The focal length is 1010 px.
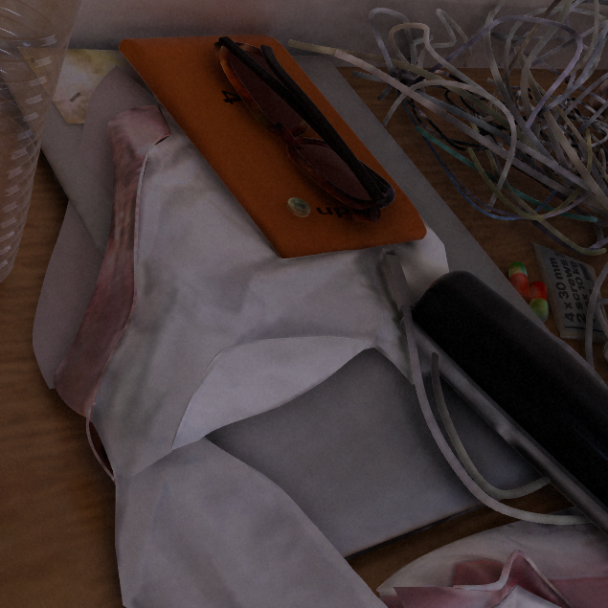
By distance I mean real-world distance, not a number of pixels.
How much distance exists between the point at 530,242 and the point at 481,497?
0.757ft

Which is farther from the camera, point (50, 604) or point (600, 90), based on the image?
point (600, 90)

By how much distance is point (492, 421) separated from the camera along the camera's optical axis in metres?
0.453

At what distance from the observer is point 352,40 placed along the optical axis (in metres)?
0.653

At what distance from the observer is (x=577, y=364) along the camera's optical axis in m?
0.474

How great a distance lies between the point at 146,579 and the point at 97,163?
21.3 centimetres

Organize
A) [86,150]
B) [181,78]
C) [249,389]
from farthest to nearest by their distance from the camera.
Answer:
[181,78]
[86,150]
[249,389]

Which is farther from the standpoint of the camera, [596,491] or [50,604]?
[596,491]

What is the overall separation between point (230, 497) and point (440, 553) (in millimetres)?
91

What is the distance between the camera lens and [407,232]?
20.39 inches

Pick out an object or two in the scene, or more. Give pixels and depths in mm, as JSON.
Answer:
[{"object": "dark case", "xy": [515, 373], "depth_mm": 444}, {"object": "glasses", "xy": [290, 112], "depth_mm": 536}]

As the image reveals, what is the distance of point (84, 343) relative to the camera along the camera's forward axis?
0.408 m

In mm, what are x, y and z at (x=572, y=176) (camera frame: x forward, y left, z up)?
(588, -158, 75)

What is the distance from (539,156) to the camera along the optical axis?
58.7 centimetres

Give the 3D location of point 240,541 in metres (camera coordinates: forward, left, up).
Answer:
(0.348, 0.021, -0.080)

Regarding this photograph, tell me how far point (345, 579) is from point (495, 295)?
0.634ft

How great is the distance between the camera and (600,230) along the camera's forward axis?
637 millimetres

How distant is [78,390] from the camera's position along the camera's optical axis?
388 mm
